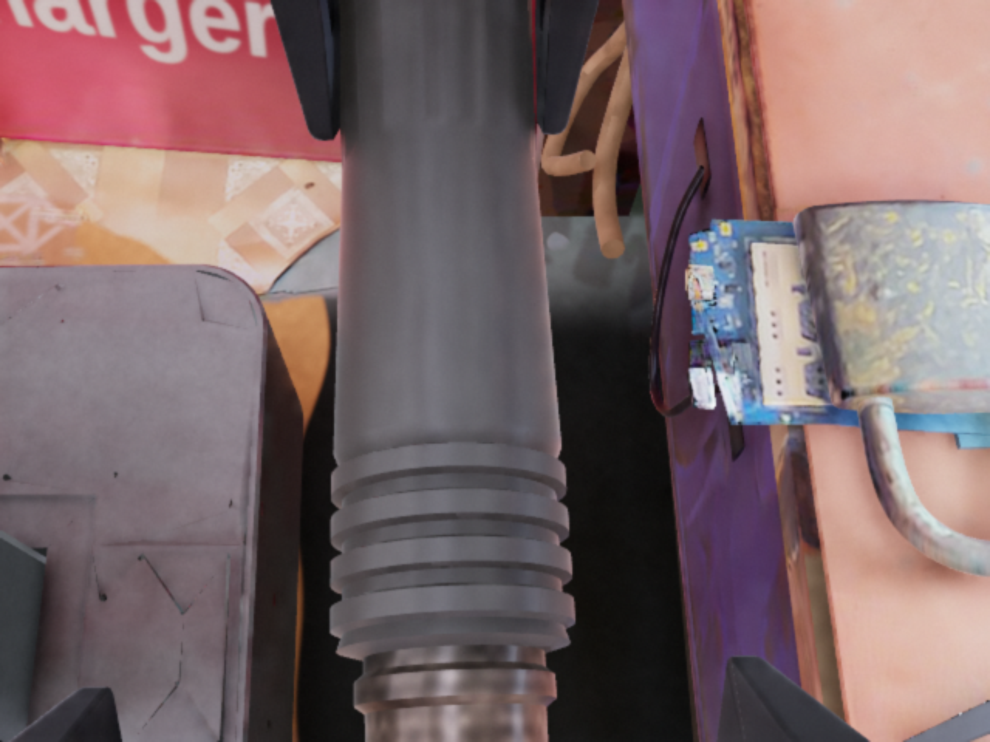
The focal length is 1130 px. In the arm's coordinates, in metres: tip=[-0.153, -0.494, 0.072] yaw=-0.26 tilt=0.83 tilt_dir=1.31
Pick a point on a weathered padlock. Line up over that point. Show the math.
Weathered padlock: at (870, 328)
Spot straight below the gripper: (427, 739)
Gap right in the picture ≈ 0.086 m
Gap up in the picture ≈ 0.078 m
Picture right, in the arm's axes = (cos(yaw), sin(yaw)) = (cos(-0.26), sin(-0.26)) = (0.966, -0.257)
Picture up, in the arm's axes = (-sin(yaw), cos(yaw)) = (0.257, 0.966)
Move = gap right × picture right + gap up × picture up = 0.086 × (0.966, -0.257) + 0.078 × (0.257, 0.966) = (0.103, 0.053) m
New position = tip + move = (-0.153, -0.494) + (0.103, 0.053) = (-0.050, -0.441) m
Distance to move = √(0.103² + 0.053²) = 0.116 m
Lined up to begin with (within 0.02 m)? 0.116 ≥ 0.02, so no
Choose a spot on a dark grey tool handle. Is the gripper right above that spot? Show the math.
Dark grey tool handle: at (436, 249)
Spot straight below the gripper: (427, 739)
Gap right in the picture ≈ 0.002 m
Gap up in the picture ≈ 0.064 m
Picture right, in the arm's axes = (cos(yaw), sin(yaw)) = (cos(-0.26), sin(-0.26)) = (0.966, -0.257)
Picture up, in the arm's axes = (-sin(yaw), cos(yaw)) = (0.257, 0.966)
Move = gap right × picture right + gap up × picture up = 0.002 × (0.966, -0.257) + 0.064 × (0.257, 0.966) = (0.018, 0.061) m
New position = tip + move = (-0.153, -0.494) + (0.018, 0.061) = (-0.135, -0.433) m
Distance to move = √(0.018² + 0.061²) = 0.064 m
Lined up (within 0.02 m)? 0.064 ≥ 0.02, so no
